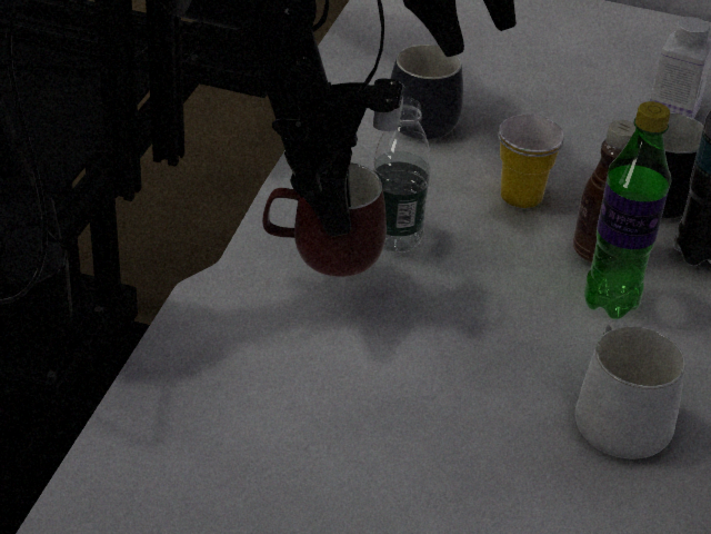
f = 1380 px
(1) What is the true 3D distance from the green soda bottle at (623, 207) to the white mug at (621, 425), in metres?
Solution: 0.22 m
(2) What is the true 3D distance from pixel (172, 347) to the yellow cup at (523, 181), in metres?
Solution: 0.45 m
(3) What is the true 3D distance from pixel (152, 198) to pixel (700, 392), in metres?
Solution: 1.65 m
(4) What is the true 3D distance from pixel (534, 433) to pixel (707, 298), in metres?
Solution: 0.29 m
(5) What is the true 3D distance from pixel (633, 503) to pixel (233, 149), in metres?
Solution: 1.84 m
(6) nearer the camera? the green soda bottle at (623, 207) or the yellow cup at (523, 181)
Solution: the green soda bottle
